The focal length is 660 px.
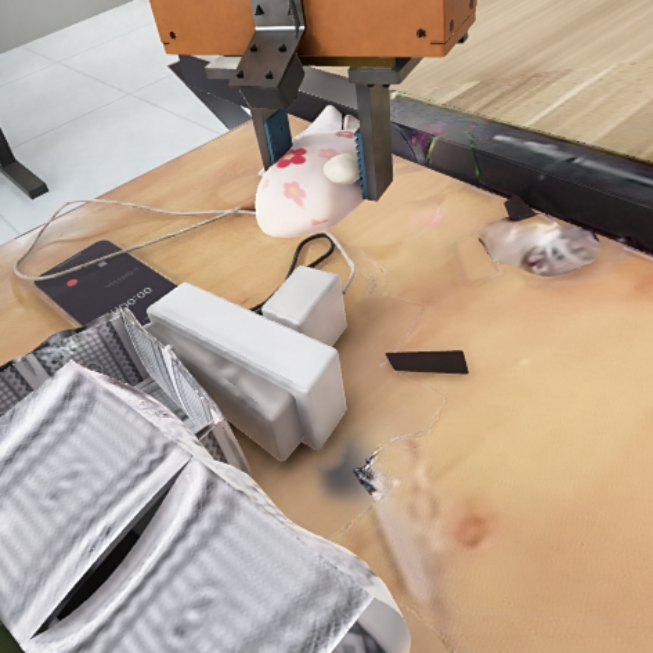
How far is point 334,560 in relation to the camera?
0.497ft

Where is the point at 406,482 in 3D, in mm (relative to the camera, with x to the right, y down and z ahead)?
(42, 83, 361)

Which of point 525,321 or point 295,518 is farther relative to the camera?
point 525,321

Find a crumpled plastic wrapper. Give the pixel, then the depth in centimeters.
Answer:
[548,256], 47.4 centimeters

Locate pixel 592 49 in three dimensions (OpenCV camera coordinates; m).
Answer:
(0.261, -0.275, 0.677)

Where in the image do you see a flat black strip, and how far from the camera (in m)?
(428,361), 0.420 m

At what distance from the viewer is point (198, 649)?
0.139 metres

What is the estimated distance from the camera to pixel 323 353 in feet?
1.199

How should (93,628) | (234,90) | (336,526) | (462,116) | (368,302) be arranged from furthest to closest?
(234,90)
(462,116)
(368,302)
(336,526)
(93,628)

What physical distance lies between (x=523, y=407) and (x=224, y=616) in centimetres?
28.1

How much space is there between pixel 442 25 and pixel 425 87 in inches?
16.09

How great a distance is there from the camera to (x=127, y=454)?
0.178 meters

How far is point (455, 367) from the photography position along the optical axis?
414 mm

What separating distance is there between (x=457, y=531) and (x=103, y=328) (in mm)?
231

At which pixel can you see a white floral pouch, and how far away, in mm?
(310, 180), 358 mm

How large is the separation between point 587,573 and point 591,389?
113 millimetres

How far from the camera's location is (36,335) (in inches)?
19.28

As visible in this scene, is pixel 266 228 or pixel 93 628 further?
pixel 266 228

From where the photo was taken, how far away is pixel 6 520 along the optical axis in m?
0.168

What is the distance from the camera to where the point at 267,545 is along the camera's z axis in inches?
6.10

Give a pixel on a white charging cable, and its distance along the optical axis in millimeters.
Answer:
(190,213), 587 millimeters
